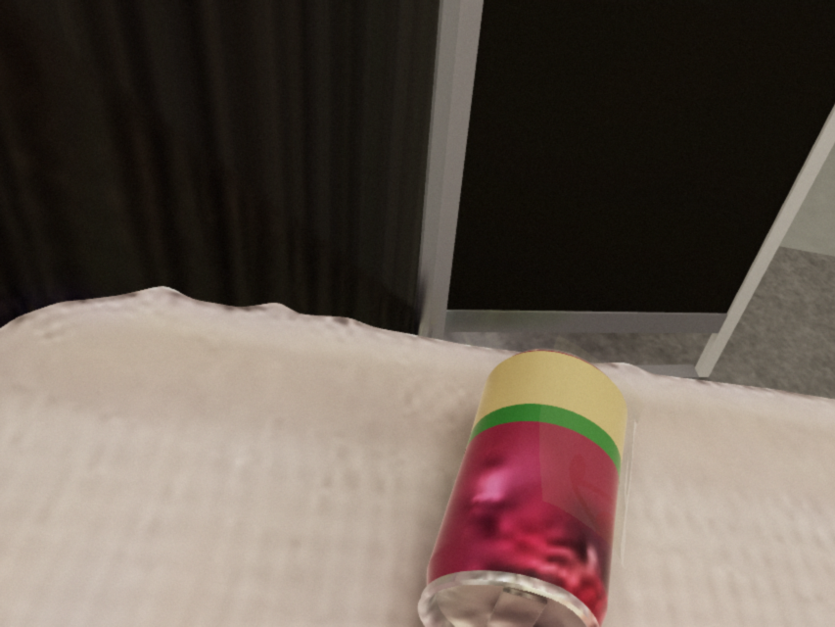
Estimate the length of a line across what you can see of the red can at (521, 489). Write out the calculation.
Physical size ≈ 5.2 cm
Endpoints: (459, 470), (625, 522)
Apparent size = sqrt((625 - 459)^2 + (522 - 470)^2) = 174 px
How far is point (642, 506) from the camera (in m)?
0.263
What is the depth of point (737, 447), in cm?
29.4
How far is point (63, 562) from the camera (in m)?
0.207
